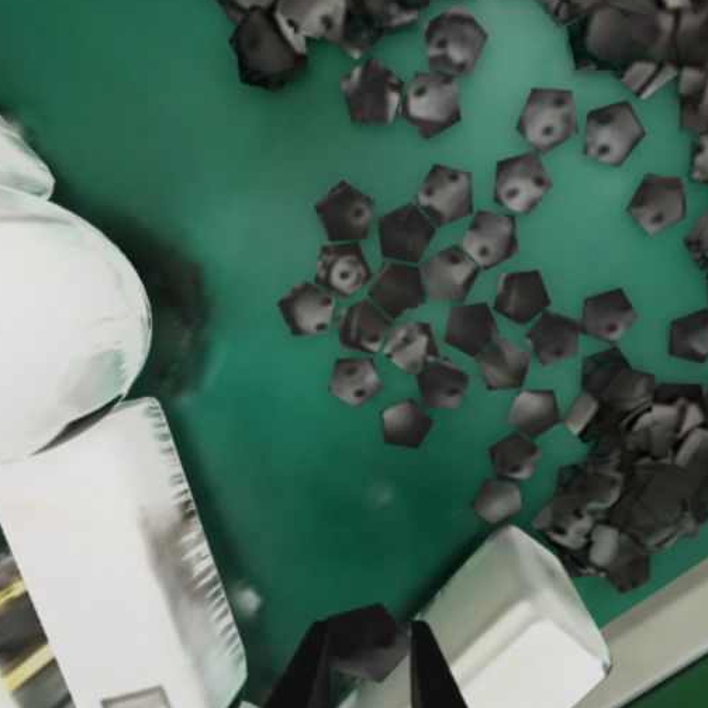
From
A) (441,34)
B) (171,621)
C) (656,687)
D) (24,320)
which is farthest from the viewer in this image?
(656,687)

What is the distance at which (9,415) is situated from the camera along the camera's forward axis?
0.253 ft

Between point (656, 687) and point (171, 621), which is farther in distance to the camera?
point (656, 687)

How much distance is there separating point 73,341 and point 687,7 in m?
0.173

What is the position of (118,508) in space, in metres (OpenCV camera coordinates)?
(-0.062, 0.041, 0.111)

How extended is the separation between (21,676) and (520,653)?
0.157 meters

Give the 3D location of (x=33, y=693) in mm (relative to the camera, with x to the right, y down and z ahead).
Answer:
(-103, 110, 141)

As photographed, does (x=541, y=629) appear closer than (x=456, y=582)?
Yes

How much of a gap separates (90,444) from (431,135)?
0.127 m

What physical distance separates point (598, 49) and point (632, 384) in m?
0.100

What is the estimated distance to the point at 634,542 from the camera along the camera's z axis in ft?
0.426

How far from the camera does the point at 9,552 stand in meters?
0.147

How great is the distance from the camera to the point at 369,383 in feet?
0.405

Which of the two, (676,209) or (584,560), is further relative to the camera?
(584,560)

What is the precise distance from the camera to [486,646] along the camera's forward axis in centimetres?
10.6

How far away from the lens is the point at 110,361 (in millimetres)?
89

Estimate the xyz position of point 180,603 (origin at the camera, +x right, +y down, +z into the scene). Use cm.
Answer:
(-4.9, 7.2, 12.1)

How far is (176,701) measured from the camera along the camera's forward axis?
12.2 centimetres

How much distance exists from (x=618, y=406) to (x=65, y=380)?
0.146 m

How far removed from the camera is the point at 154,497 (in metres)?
0.119

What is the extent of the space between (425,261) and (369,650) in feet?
0.313

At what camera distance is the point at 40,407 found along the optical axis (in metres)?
0.080

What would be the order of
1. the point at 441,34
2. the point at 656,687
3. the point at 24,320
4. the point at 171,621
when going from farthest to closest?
the point at 656,687 → the point at 171,621 → the point at 441,34 → the point at 24,320
